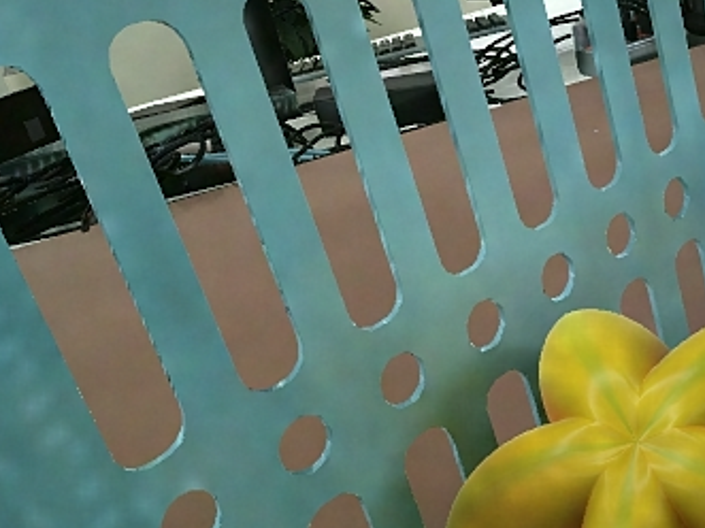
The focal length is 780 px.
If I'm looking through this camera, how far away is the spot at pixel [495, 505]?
Options: 4.8 cm | 9.6 cm | 2.4 cm
9.6 cm
Which is nearer in depth, the spot at pixel [130, 320] or the spot at pixel [552, 3]?
Options: the spot at pixel [130, 320] | the spot at pixel [552, 3]
the spot at pixel [130, 320]
Q: distance between the spot at pixel [495, 505] and the spot at pixel [569, 331]?
Options: 2.4 cm | 24.6 cm | 5.3 cm | 11.4 cm
2.4 cm
For the spot at pixel [28, 218] and the spot at pixel [416, 471], which is farther from the camera?
Options: the spot at pixel [416, 471] | the spot at pixel [28, 218]
the spot at pixel [28, 218]
